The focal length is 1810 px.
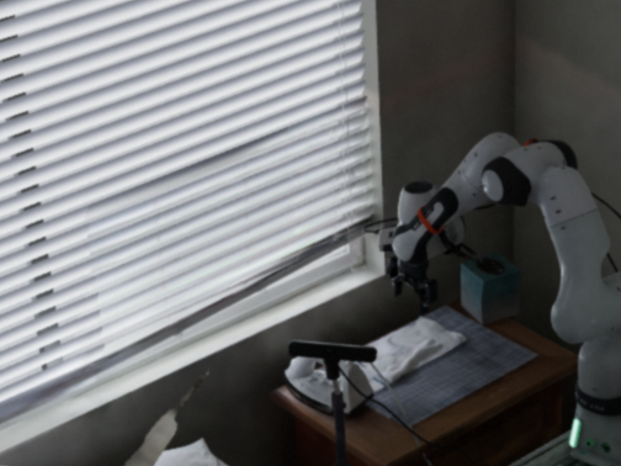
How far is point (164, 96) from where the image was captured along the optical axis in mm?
4005

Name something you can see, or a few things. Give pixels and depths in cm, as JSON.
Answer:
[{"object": "grey woven placemat", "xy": [444, 375], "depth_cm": 439.0}, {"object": "window blinds", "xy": [1, 409], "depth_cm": 401.2}, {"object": "white cloth", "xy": [392, 360], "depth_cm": 443.9}, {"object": "tissue box", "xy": [489, 277], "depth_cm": 453.3}]

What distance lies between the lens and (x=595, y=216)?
3.699m

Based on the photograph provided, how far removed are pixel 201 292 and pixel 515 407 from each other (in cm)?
81.3

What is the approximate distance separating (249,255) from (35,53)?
858mm

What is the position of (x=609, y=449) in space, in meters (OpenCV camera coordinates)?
(0.628, 0.455, 3.795)

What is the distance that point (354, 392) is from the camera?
4.230m

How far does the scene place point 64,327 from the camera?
4.047m

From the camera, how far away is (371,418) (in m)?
4.251

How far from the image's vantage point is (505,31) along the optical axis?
4.563m

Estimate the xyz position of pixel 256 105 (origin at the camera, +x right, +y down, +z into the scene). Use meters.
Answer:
(-0.123, -0.293, 4.164)

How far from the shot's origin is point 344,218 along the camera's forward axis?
4481 millimetres

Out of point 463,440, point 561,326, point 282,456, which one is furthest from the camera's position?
point 282,456

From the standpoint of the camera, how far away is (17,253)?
3.890 metres

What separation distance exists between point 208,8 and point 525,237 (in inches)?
49.94

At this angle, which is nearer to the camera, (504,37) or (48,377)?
(48,377)

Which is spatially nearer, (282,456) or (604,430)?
(604,430)

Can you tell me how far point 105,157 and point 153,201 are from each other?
175 mm
